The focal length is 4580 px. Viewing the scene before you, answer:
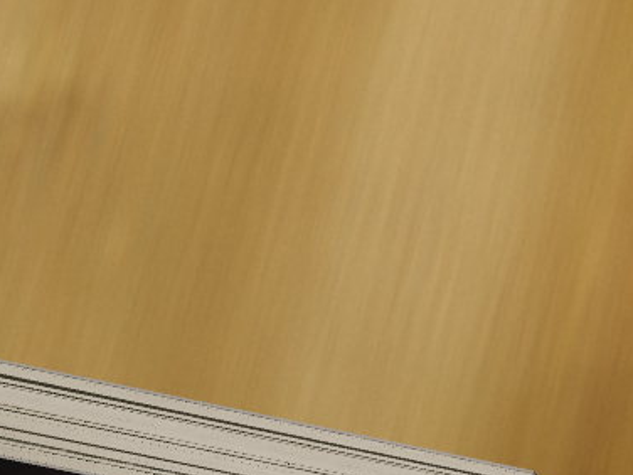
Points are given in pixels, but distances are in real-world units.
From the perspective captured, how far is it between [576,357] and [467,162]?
0.110 ft

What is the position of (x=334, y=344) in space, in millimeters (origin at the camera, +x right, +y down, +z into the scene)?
(2, 15, 641)

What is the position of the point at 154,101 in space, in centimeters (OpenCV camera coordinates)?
(-2.3, -1.9, 65.5)

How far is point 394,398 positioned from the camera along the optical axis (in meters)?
0.638

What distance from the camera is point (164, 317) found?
2.105 feet

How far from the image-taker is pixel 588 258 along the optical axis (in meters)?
0.648

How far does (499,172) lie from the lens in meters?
0.653

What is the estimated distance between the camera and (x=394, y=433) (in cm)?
63.6

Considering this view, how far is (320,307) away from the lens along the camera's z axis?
0.643m

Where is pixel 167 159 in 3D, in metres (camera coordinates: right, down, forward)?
(-0.021, -0.011, 0.652)

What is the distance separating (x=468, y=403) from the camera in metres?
0.638

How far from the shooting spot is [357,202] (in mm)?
650

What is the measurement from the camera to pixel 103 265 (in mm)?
644
